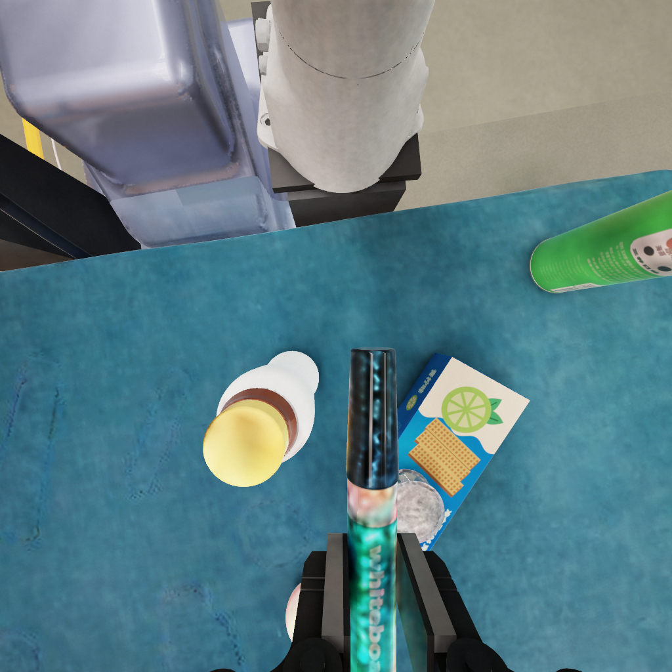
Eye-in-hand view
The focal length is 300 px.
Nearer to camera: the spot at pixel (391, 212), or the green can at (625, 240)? The green can at (625, 240)
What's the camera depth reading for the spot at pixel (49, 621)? Approx. 35.9cm
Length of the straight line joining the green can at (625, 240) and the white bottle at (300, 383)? Approx. 28.5cm
